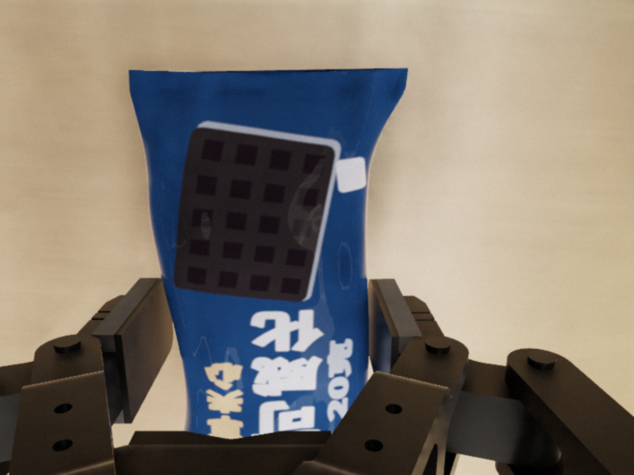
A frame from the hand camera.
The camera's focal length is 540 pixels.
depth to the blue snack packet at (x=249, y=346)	0.135 m
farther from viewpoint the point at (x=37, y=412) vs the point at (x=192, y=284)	the point at (x=192, y=284)
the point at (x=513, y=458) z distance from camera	0.103 m
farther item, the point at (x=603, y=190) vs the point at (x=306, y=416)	the point at (x=603, y=190)
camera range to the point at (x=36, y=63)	0.166 m
